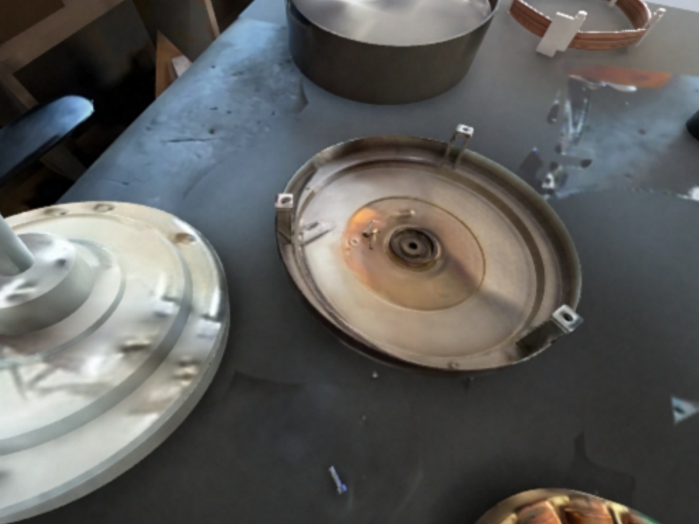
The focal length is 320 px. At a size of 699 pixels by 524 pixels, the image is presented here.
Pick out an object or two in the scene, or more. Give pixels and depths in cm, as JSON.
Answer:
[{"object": "round metal cover", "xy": [480, 309], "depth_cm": 22.3}, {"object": "copper coil", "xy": [642, 22], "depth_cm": 40.3}, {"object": "cream fan motor housing", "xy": [33, 311], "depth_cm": 12.9}, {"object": "round metal container", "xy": [354, 44], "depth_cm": 28.8}]

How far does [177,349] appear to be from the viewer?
0.527ft

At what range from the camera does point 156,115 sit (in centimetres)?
31.2

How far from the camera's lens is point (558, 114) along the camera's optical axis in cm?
35.0

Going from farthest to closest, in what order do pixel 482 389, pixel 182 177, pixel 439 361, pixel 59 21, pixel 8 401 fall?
pixel 59 21
pixel 182 177
pixel 482 389
pixel 439 361
pixel 8 401

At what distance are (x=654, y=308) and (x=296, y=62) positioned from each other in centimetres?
39.9

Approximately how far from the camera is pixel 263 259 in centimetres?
25.1

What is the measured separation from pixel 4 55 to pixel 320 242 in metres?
0.700

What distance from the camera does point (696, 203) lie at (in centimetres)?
30.9

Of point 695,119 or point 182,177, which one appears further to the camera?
point 695,119

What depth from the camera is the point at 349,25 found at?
1.049 ft

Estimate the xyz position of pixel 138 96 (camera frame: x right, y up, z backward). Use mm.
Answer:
(-705, 547, -989)

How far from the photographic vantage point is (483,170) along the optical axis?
0.289 metres

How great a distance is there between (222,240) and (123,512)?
0.611 feet

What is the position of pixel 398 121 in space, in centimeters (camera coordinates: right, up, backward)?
(4.7, 14.4, -33.1)

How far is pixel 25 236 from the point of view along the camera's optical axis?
0.144 m

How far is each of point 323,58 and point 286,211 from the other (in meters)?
0.208

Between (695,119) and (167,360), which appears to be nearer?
(167,360)
